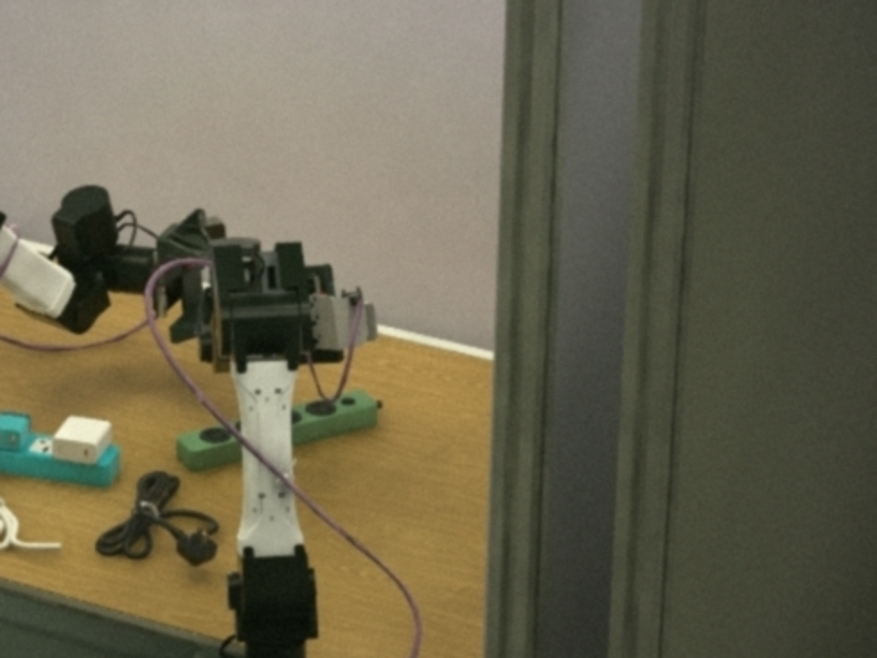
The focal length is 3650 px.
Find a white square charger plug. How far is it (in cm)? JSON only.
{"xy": [79, 439], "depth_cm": 404.4}
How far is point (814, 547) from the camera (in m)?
3.548
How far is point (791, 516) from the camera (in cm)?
345.7
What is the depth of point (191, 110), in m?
4.436
